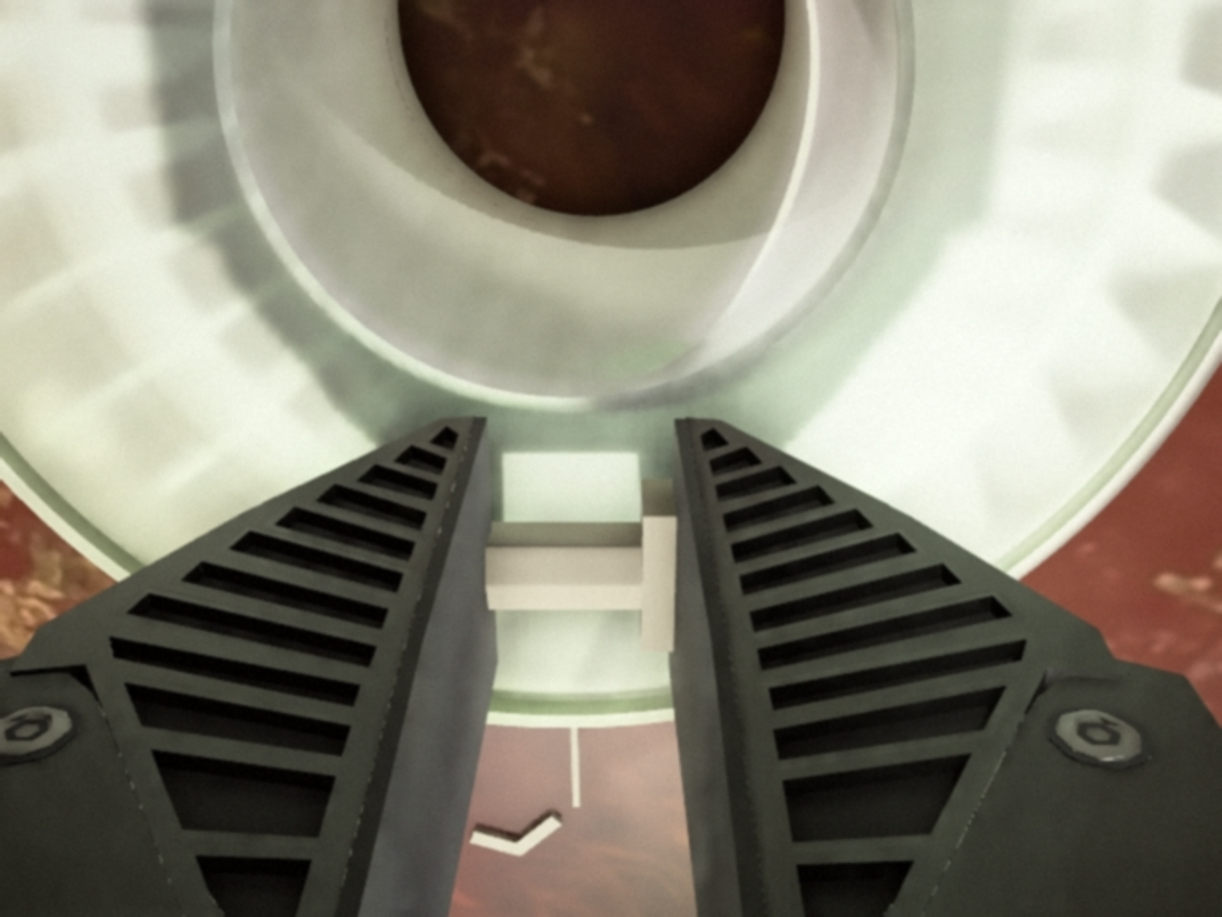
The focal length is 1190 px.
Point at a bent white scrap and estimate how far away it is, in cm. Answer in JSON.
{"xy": [521, 842], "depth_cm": 26.0}
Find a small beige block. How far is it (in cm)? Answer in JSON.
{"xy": [597, 581], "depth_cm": 11.1}
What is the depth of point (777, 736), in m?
0.07
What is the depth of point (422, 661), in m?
0.08
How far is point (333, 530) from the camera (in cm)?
9.3
